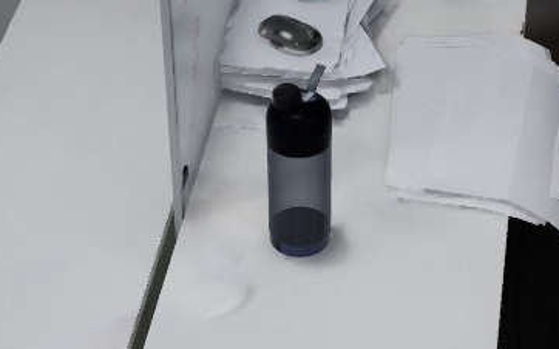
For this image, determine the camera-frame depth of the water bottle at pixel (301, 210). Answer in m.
2.11 metres.

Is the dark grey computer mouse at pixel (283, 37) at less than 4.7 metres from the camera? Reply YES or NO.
YES.

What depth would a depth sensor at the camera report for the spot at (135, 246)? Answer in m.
2.17 metres.

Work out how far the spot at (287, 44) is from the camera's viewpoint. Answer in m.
2.38 metres.

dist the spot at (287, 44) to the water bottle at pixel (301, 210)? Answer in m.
0.35 metres.

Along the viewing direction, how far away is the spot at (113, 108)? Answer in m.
2.40 metres.

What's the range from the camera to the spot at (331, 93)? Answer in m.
2.37 metres.

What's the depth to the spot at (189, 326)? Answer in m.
2.06 metres.

